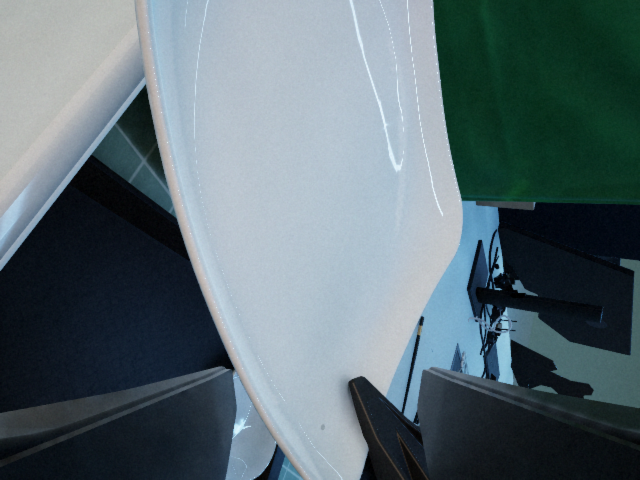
**What is the distance between the camera and the monitor stand at pixel x=535, y=304?
A: 32.0 inches
B: 58.3 inches**
B

**What is the distance between the camera and the spot at pixel x=590, y=35?
A: 4.7 inches
B: 2.2 inches
C: 21.2 inches
D: 10.0 inches**
C

**What is the distance between the camera and the spot at pixel x=254, y=140?
A: 7.3 inches
B: 14.1 inches
C: 27.2 inches
D: 3.8 inches**
A

**What is the distance between the camera and the spot at pixel x=53, y=442?
A: 1.0 inches
B: 1.5 inches**
B

